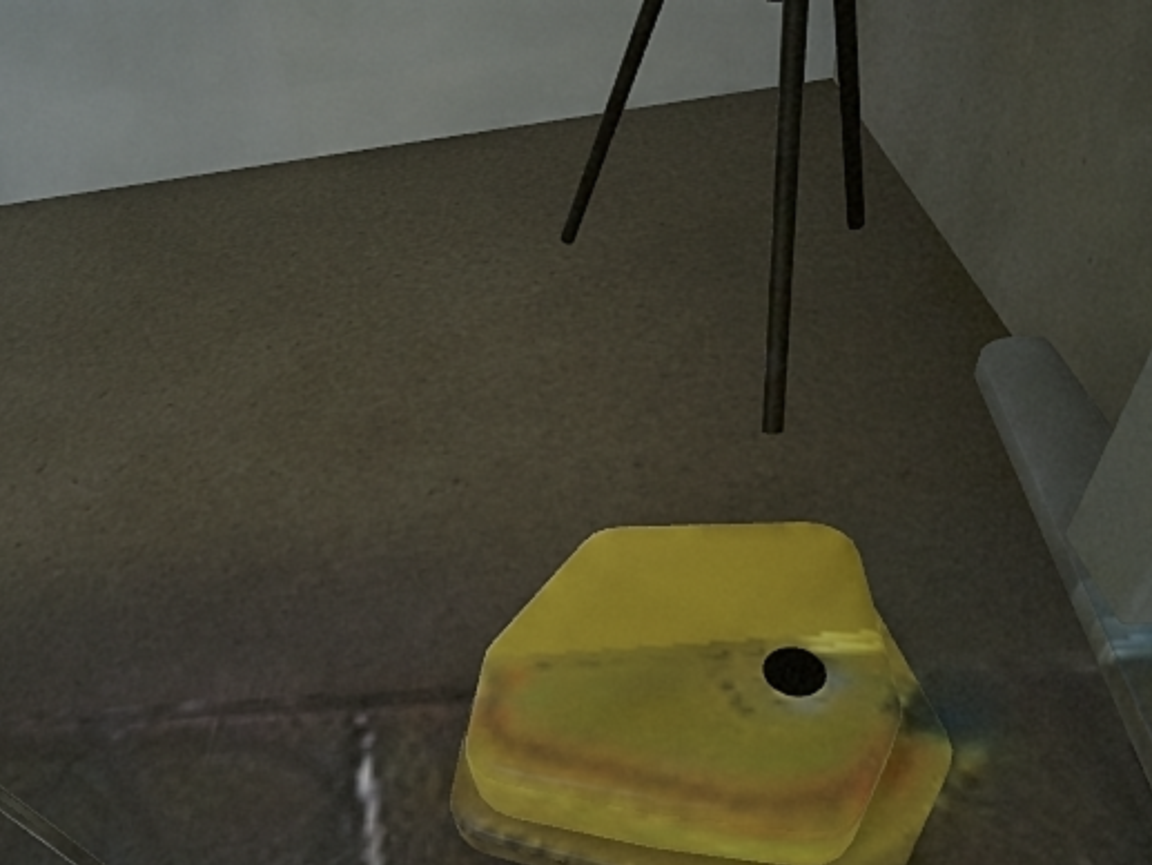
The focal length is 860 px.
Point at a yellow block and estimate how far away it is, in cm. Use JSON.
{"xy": [625, 701], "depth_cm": 49.5}
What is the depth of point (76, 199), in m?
1.421
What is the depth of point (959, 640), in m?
0.569
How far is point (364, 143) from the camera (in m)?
1.348
